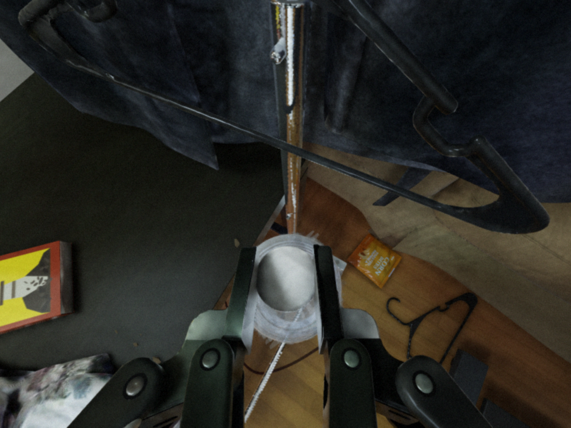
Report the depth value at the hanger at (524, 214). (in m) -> Estimated at 0.14 metres.
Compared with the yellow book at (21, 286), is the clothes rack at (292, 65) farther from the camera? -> no
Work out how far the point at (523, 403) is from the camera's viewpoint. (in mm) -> Roughly 657 millimetres.
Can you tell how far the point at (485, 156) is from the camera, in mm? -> The depth is 113 millimetres.
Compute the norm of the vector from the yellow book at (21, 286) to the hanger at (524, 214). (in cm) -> 57 centimetres or so.
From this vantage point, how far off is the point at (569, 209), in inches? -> 14 inches, roughly.
